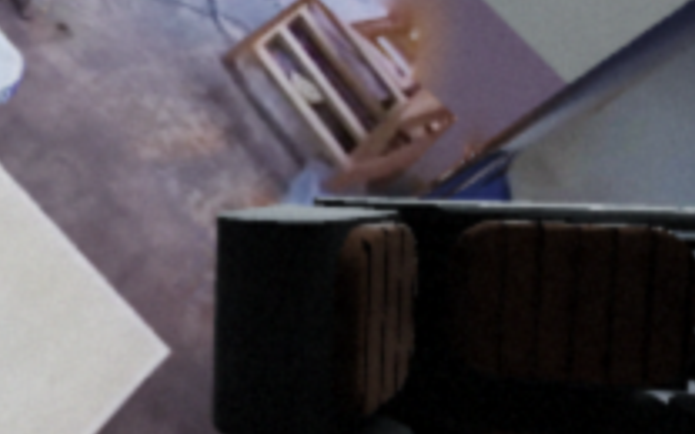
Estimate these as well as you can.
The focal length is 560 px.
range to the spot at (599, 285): 6.9 cm
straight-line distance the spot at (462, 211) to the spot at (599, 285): 1.6 cm
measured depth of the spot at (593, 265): 6.9 cm
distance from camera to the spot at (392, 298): 5.6 cm
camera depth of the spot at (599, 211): 7.2 cm
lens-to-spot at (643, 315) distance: 6.9 cm
